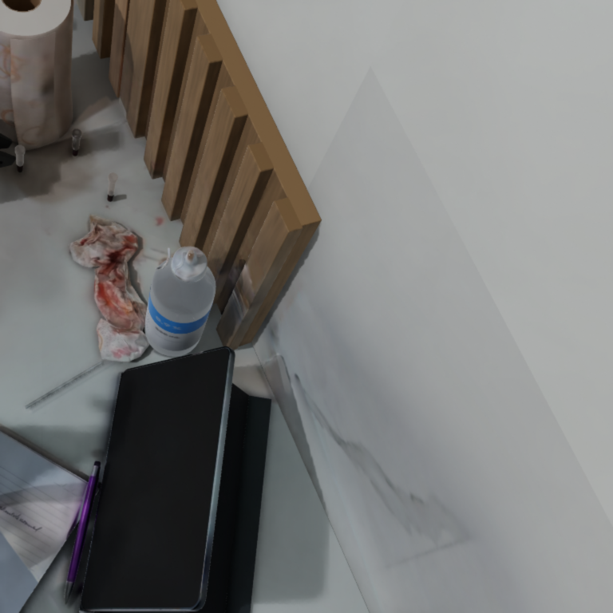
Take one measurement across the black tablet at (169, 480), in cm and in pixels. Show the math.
Actual span ≈ 18.0 cm
Endpoints: (103, 474), (262, 490)
Span in pixels = sqrt((262 - 103)^2 + (490 - 474)^2) = 160 px
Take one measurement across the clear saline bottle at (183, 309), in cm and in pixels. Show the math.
Actual span ≈ 6.7 cm
Endpoints: (148, 300), (208, 316)
Span in pixels = sqrt((208 - 148)^2 + (316 - 300)^2) = 62 px
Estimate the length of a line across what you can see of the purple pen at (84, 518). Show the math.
Actual span ≈ 14.8 cm
Endpoints: (65, 604), (97, 461)
Span in pixels = sqrt((97 - 65)^2 + (604 - 461)^2) = 147 px
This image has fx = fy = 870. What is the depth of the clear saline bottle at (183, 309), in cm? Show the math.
Depth = focal length * actual span / span in pixels = 870 * 6.7 / 62 = 94.0 cm
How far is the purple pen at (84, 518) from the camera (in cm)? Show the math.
Depth = focal length * actual span / span in pixels = 870 * 14.8 / 147 = 87.6 cm
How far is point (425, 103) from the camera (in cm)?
59.0
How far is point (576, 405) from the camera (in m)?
0.542
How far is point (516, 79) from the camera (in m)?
0.501
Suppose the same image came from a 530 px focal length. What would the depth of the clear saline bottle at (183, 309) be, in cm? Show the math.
Depth = focal length * actual span / span in pixels = 530 * 6.7 / 62 = 57.3 cm
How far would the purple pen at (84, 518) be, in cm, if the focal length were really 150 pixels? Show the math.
Depth = focal length * actual span / span in pixels = 150 * 14.8 / 147 = 15.1 cm
